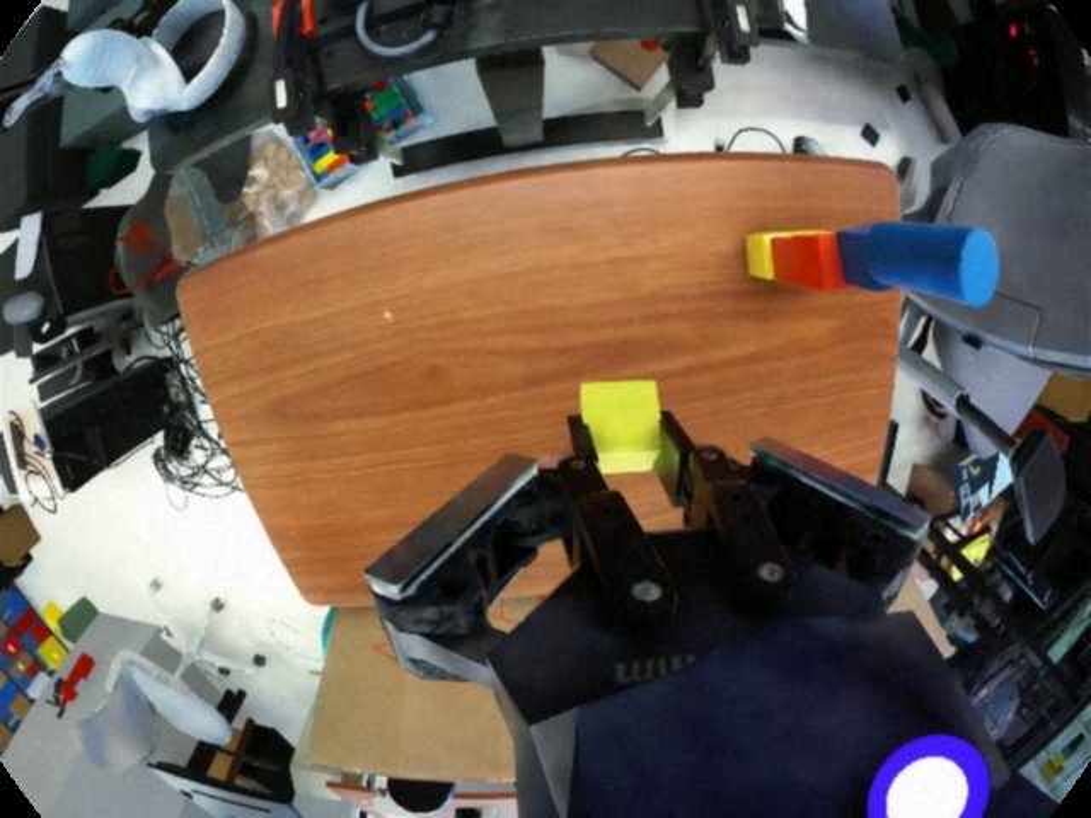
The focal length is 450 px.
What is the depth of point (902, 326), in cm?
60.0
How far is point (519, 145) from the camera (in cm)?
83.8
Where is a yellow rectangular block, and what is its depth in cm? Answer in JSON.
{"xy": [754, 254], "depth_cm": 26.2}
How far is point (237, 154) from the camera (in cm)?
80.1
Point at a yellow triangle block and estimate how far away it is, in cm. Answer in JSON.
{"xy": [612, 421], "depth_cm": 16.1}
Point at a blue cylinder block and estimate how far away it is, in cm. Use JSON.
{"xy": [965, 261], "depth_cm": 10.3}
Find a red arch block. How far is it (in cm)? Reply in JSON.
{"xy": [817, 256], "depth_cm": 19.4}
